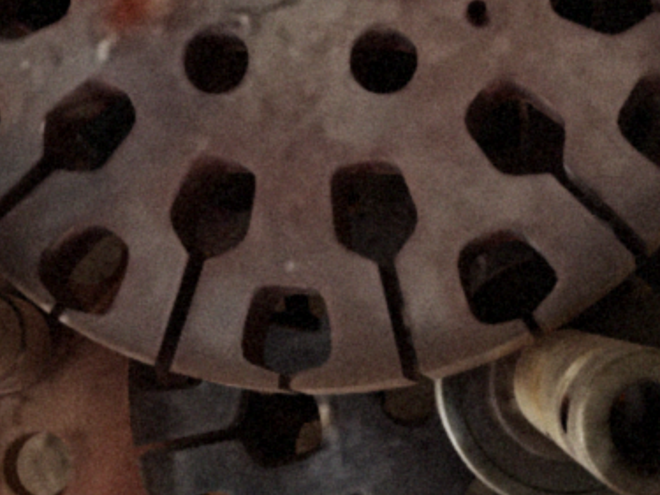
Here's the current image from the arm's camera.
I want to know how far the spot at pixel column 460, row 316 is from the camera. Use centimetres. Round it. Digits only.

23

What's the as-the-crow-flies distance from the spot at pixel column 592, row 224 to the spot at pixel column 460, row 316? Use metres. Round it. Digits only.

0.02

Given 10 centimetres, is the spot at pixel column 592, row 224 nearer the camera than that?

No

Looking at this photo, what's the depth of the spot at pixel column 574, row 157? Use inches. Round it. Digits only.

9

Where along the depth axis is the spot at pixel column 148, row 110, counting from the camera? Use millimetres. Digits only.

239

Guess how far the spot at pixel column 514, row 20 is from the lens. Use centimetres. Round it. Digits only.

23

